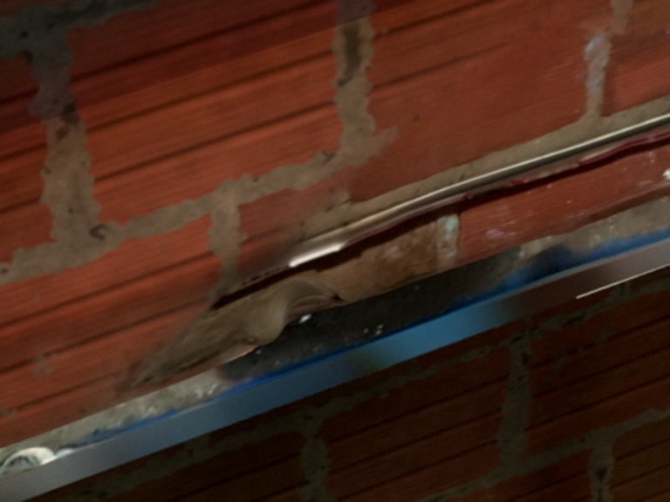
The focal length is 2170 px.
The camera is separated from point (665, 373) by 2.0 meters.
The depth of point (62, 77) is 1.3 meters.
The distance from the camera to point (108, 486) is 1.8 meters.
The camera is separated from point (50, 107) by 1.3 meters.
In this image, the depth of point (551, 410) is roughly 2.0 meters.
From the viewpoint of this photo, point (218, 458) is 1.8 meters away.
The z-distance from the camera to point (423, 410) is 1.9 meters.
